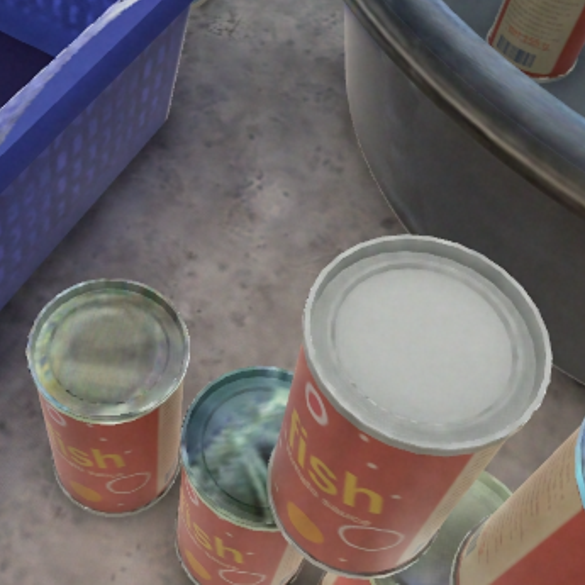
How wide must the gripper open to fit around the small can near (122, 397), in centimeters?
4.6
